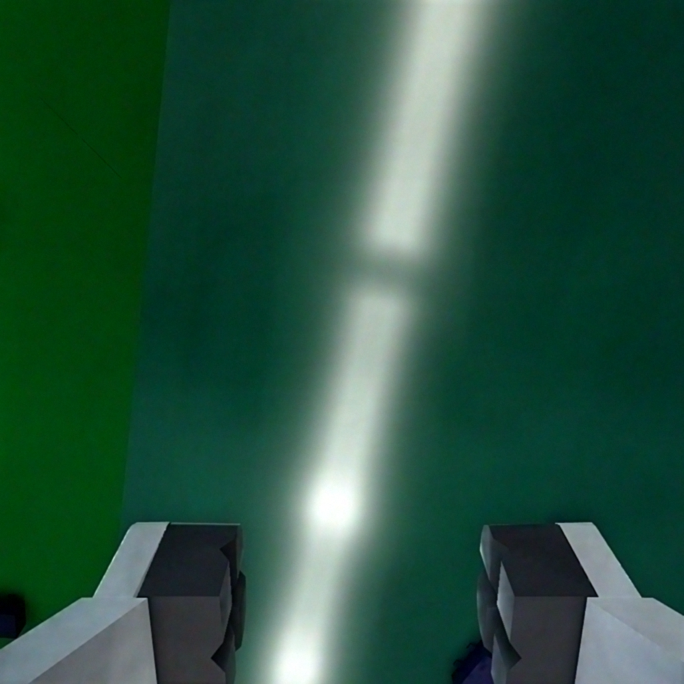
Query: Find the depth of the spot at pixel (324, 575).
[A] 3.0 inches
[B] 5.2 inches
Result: [B] 5.2 inches
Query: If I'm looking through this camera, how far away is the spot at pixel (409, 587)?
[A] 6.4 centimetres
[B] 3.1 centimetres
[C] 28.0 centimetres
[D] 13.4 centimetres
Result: [D] 13.4 centimetres
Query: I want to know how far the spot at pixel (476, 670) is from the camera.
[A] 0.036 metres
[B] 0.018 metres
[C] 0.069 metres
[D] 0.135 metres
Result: [D] 0.135 metres
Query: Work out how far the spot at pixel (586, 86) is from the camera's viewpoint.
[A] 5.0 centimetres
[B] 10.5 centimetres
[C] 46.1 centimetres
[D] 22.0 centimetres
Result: [B] 10.5 centimetres
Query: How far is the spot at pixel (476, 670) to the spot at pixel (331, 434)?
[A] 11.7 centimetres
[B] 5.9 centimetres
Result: [B] 5.9 centimetres
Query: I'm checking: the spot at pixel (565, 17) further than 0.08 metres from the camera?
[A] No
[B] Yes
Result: [B] Yes
